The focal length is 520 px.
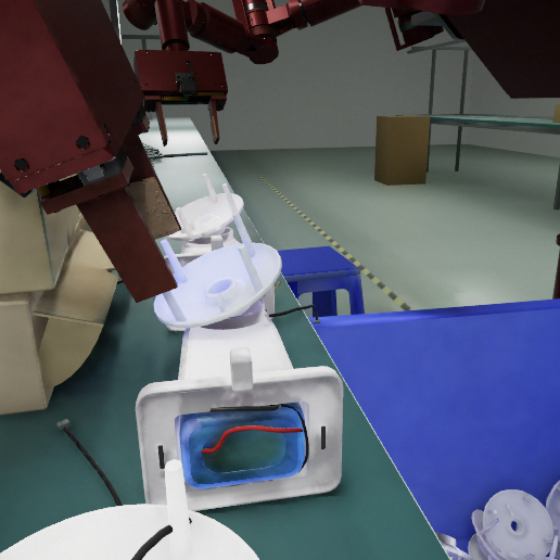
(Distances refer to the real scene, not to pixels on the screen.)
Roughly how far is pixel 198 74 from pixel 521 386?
67.6cm

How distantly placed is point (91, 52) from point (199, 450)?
0.611ft

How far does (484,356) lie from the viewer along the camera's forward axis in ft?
2.062

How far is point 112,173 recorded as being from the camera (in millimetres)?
220

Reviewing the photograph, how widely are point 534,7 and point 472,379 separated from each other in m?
0.495

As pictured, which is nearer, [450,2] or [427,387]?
[450,2]

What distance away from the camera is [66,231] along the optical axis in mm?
396

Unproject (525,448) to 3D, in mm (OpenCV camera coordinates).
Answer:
(325, 222, 682)

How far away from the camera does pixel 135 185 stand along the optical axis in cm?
32.2

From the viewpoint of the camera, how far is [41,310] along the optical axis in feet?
1.035

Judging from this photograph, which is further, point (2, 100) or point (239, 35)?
point (239, 35)

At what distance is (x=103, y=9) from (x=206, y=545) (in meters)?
0.288

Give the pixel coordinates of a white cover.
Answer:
(212, 278)

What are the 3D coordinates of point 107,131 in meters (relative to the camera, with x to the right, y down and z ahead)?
(-0.071, -0.061, 0.213)

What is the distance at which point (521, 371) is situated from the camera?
25.37 inches

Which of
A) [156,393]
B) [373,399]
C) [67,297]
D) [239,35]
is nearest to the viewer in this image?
[156,393]

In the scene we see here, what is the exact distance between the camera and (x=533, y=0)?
2.137 ft

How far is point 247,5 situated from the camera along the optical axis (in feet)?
3.617
